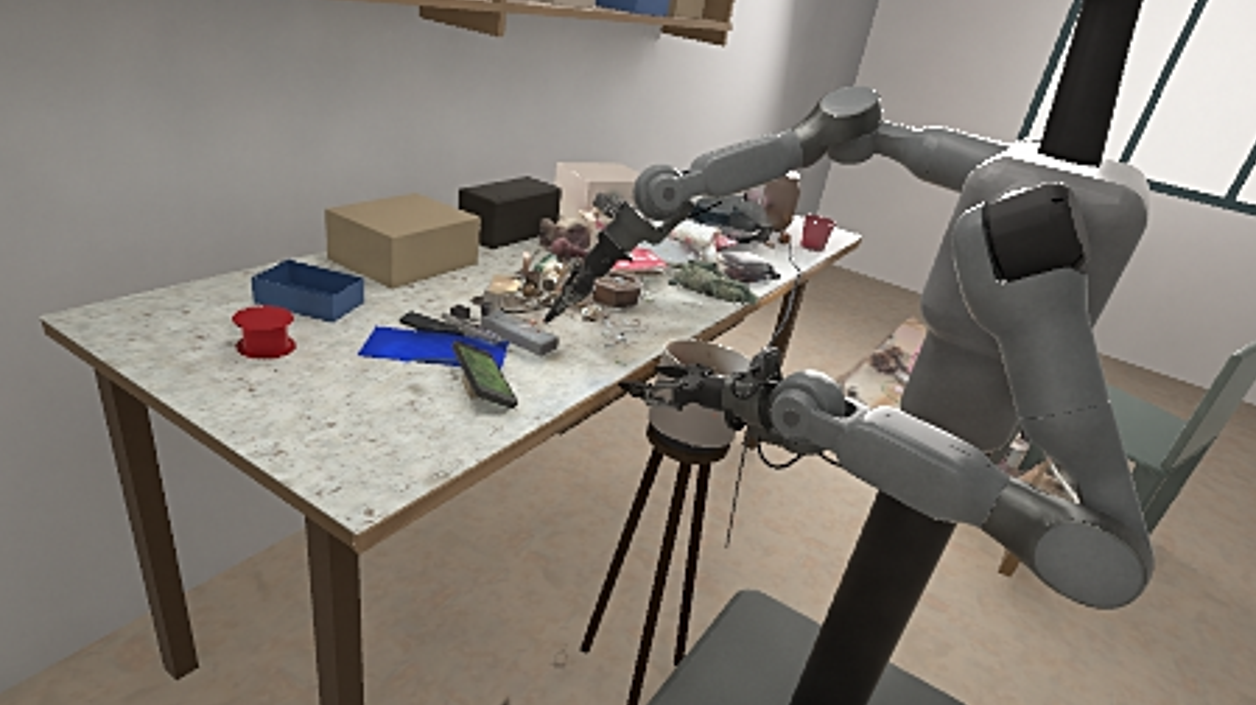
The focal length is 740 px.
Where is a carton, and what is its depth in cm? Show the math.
Location: (362, 244)
Edges: (327, 253), (480, 227)
Apparent size = sqrt((480 - 327)^2 + (253 - 227)^2) = 155 px
Physical size ≈ 32.3 cm
Distance from the camera = focal length * physical size / apparent size = 740 * 32.3 / 155 = 154.2 cm
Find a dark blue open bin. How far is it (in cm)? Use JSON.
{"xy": [292, 281], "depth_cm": 144.0}
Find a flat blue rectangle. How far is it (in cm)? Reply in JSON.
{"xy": [446, 356], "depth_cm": 128.8}
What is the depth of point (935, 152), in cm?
118.9
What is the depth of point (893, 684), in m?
1.621
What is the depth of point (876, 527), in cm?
121.1
